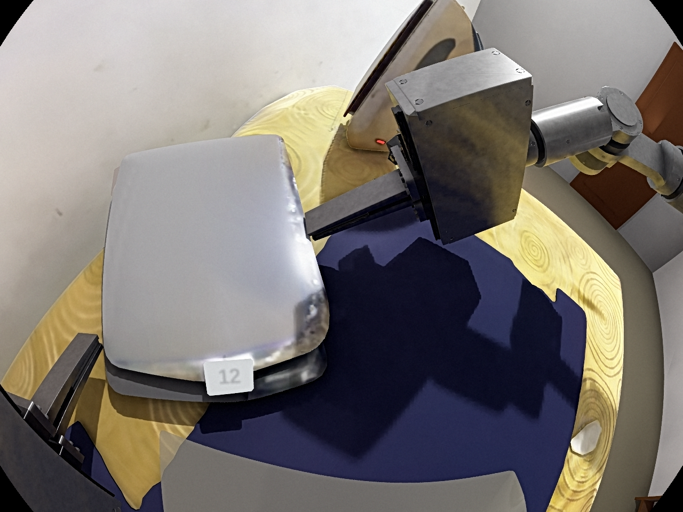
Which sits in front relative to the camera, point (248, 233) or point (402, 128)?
That would be point (402, 128).
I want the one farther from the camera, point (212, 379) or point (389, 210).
point (389, 210)
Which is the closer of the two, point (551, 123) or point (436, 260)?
Point (551, 123) is closer.
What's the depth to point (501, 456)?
Estimated at 0.182 m.
